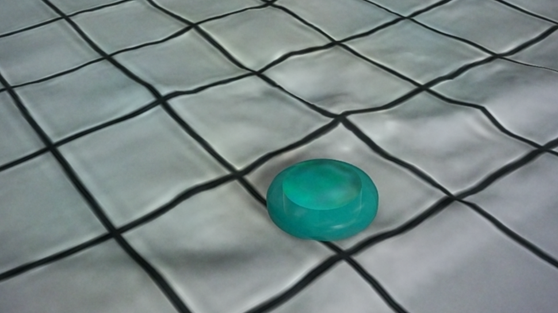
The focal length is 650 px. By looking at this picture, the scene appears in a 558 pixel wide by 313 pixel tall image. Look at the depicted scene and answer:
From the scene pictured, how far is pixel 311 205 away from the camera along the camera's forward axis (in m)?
0.16

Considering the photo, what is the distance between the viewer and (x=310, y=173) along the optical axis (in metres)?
0.17

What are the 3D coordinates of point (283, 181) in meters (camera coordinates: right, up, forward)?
(0.001, -0.006, 0.170)

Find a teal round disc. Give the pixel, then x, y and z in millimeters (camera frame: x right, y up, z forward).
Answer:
(339,186), at (15, -8, 166)

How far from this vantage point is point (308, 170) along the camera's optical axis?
17.2cm

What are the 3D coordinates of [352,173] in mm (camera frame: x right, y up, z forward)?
(19, -5, 171)

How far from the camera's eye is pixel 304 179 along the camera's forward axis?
16.8 cm

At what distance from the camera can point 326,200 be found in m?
0.16

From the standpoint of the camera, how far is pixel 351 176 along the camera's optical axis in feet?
0.56

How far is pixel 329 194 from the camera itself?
163 mm

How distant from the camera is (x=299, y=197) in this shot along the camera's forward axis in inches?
6.44
